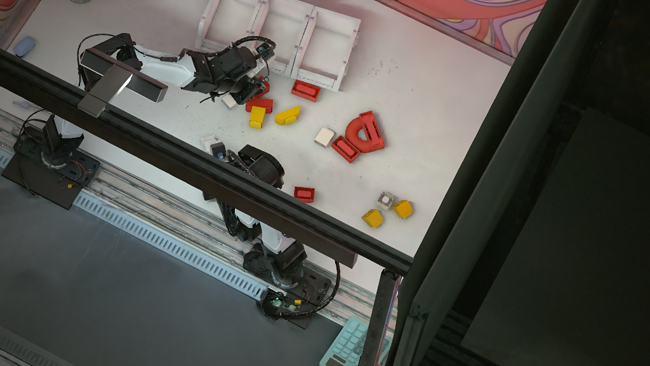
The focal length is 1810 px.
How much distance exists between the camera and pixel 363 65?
4378 millimetres

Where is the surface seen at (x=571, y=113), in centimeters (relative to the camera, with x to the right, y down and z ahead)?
(59.5, -16.8, 437.4)

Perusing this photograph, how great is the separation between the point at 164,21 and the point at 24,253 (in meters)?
0.682

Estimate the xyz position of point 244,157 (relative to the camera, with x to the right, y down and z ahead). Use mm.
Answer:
(-173, -54, 3897)

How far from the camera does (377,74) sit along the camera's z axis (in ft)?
14.338

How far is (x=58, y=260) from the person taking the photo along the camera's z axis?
4.120 m

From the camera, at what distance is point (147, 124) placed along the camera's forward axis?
3.204 m

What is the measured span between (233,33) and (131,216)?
0.539 meters

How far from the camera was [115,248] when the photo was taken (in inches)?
163.06

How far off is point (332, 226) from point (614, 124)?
4.586ft

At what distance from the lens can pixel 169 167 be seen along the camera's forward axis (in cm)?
324.3

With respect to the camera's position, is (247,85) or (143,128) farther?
(247,85)

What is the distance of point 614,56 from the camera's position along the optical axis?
13.728ft

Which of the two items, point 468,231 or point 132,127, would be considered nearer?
point 132,127

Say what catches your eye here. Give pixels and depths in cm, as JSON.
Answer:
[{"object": "white storage bin", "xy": [331, 31], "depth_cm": 441.0}, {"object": "red toy brick", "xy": [249, 106], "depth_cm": 427.9}, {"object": "yellow curved toy brick", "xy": [292, 112], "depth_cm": 427.6}, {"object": "blue stapler", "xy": [20, 51], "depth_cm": 429.2}]

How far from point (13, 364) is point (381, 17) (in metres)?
1.231

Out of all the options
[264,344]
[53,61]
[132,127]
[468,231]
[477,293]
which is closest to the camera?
[132,127]

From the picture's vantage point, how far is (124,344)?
13.274 feet
